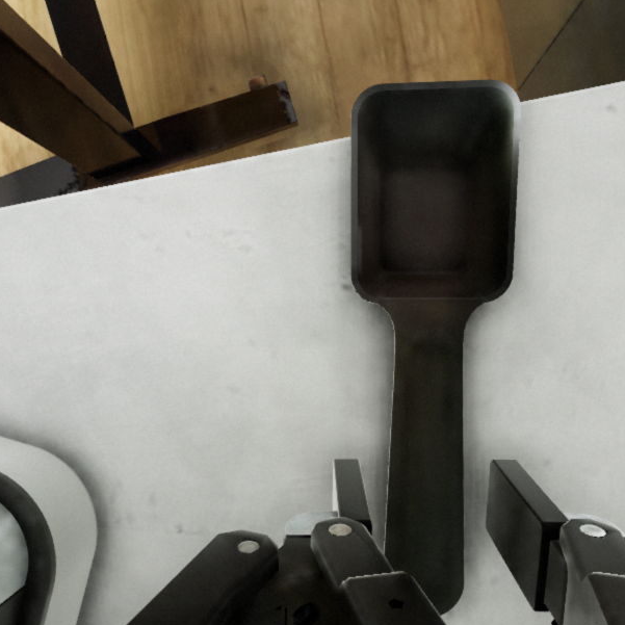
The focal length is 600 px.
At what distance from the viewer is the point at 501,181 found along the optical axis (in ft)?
0.539

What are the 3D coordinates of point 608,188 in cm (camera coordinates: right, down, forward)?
(8.8, -3.7, 18.5)

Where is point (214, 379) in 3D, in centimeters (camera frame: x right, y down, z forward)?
(-3.1, 2.1, 18.8)

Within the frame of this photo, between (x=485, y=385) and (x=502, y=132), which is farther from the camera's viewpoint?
(x=485, y=385)

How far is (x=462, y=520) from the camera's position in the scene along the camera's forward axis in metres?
0.173

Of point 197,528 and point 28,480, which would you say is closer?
point 28,480

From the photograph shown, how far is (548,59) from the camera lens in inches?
32.92

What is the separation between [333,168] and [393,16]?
106.4 cm

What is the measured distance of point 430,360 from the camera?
171mm

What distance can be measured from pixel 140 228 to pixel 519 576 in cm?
14.6

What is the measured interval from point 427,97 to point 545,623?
15.7cm

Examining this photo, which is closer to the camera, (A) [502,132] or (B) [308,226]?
(A) [502,132]

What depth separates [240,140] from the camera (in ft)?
3.323

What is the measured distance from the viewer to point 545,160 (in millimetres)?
186

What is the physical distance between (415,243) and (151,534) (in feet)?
0.405

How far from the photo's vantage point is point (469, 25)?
3.660 ft

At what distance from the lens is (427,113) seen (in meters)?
0.165
